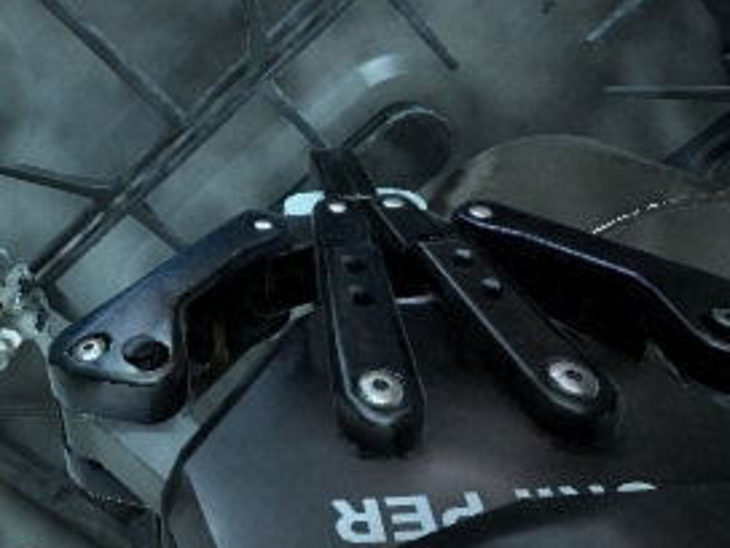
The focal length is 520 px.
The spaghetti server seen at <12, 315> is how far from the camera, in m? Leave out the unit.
0.273

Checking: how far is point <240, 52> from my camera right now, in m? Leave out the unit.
0.301

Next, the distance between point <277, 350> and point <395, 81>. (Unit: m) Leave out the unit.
0.275

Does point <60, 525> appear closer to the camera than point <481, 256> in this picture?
no

